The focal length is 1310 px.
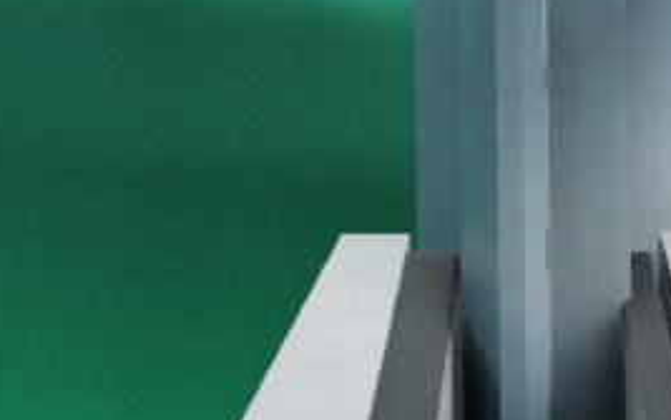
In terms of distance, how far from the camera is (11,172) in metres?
0.32

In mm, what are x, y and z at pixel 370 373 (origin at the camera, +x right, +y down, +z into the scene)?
(2, 8, 61)

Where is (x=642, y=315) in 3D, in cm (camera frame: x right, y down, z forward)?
(1.6, 0.5, 6.7)

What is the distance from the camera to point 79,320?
0.31m

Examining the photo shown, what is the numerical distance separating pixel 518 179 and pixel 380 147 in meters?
0.28

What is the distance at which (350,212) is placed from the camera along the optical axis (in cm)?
34.0

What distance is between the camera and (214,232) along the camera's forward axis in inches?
12.89

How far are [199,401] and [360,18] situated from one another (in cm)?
11.8

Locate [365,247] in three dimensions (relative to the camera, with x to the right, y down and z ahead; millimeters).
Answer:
(2, 2, 77)

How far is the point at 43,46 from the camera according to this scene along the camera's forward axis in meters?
0.34

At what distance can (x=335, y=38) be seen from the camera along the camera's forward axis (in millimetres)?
359

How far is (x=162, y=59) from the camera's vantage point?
0.34 m

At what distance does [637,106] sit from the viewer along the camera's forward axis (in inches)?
3.24

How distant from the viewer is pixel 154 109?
33.6cm
